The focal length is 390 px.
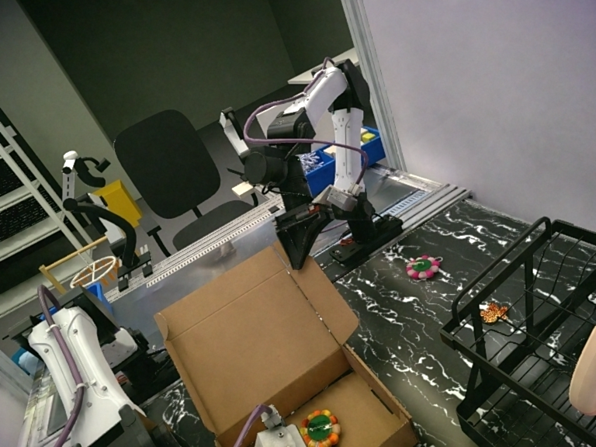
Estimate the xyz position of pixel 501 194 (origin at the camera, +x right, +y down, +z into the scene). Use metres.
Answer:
(0.503, -0.072, 0.957)

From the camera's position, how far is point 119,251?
137.3cm

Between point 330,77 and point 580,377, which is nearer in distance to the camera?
point 580,377

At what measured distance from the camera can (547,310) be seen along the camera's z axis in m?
0.664

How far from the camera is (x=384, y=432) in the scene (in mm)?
590

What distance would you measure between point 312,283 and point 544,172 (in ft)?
1.791

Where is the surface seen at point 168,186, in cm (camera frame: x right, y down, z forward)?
(-74.9, -21.2, 223.3)

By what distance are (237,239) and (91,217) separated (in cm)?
46.6

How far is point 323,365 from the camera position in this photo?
2.238 feet

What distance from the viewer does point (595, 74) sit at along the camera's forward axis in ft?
2.070

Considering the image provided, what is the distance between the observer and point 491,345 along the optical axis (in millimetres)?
649

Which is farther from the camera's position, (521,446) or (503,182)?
(503,182)

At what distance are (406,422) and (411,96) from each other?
0.834 meters

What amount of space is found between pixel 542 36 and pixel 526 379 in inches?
22.52

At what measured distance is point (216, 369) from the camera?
672 mm

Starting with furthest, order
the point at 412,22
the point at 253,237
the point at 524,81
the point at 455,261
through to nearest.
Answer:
the point at 253,237 > the point at 412,22 > the point at 455,261 > the point at 524,81

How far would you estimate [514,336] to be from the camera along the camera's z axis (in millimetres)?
647
